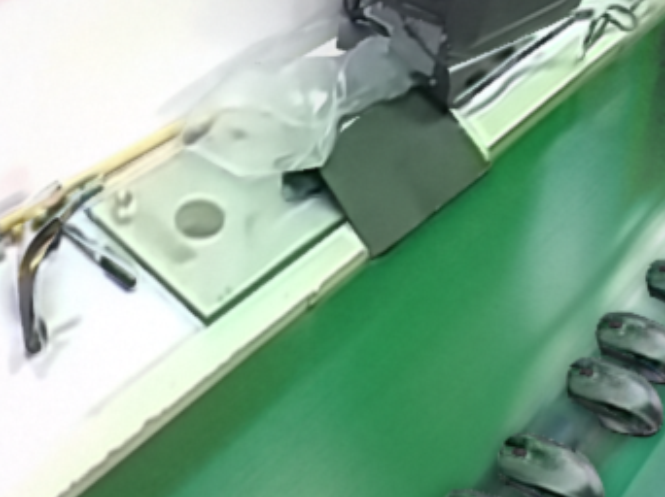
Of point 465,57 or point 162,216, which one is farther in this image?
point 465,57

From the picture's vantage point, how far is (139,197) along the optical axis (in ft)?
2.767

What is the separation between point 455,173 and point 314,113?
198 millimetres

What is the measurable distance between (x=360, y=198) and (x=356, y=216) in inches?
1.12

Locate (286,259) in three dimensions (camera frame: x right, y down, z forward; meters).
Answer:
(-0.052, 0.013, 0.814)

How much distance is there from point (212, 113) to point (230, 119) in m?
0.025

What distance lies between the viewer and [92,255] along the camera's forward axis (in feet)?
2.576

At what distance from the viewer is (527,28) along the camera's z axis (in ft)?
3.605

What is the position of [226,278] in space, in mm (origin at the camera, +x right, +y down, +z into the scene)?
(-118, 34, 791)

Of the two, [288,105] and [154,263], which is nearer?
[154,263]

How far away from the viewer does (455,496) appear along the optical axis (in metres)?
0.659

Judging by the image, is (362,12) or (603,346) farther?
(362,12)

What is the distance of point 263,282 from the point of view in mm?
793

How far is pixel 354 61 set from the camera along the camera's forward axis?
0.959m

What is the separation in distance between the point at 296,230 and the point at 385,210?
4.46 inches

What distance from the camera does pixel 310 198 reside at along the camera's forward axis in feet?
2.854

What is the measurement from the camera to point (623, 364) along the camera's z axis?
2.574 ft
